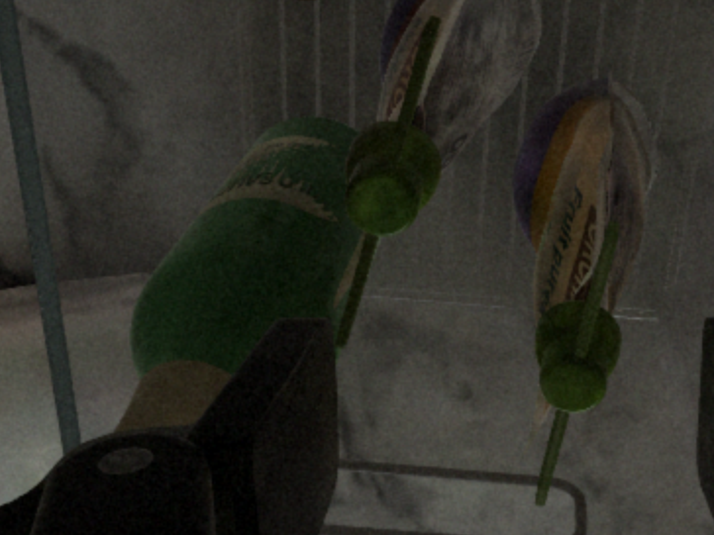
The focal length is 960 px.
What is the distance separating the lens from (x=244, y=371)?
103 mm

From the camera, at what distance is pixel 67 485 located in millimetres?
75

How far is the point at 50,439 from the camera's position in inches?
14.55

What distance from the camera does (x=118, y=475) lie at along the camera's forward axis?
76 millimetres

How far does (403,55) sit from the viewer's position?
8.20 inches
